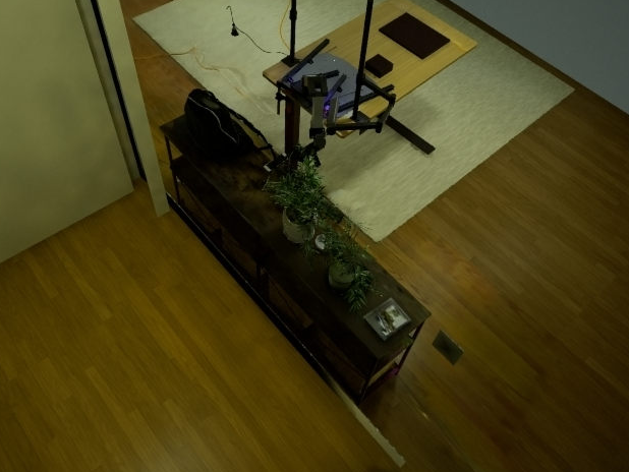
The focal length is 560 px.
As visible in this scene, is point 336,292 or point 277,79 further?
point 277,79

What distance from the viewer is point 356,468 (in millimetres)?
2962

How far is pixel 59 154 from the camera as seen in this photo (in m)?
3.248

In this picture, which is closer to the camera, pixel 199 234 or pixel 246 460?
pixel 246 460

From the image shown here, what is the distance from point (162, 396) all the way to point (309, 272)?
115.2 cm

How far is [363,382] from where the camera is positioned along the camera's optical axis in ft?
9.673

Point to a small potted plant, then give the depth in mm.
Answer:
[342, 281], 2596 mm

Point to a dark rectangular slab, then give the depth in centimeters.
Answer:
(421, 42), 350.8 centimeters

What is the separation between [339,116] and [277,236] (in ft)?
2.628

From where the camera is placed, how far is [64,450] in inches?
115.08

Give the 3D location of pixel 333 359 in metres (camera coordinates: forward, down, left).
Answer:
(3.114, 0.681, -0.104)

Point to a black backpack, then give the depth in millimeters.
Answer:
(215, 130), 2834 millimeters

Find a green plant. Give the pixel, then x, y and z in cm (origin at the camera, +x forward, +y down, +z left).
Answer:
(295, 225), at (267.2, -5.1, 8.9)

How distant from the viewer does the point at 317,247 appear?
2802 millimetres

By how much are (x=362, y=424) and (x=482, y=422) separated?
67.5 centimetres

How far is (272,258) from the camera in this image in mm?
3106

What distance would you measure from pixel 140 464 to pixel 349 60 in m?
2.547

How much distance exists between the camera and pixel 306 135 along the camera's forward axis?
14.035ft

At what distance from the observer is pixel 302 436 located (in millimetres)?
3035

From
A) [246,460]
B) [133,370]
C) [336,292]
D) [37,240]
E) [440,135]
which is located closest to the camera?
[336,292]

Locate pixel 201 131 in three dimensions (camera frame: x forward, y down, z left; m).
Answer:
(2.895, -0.537, 0.584)
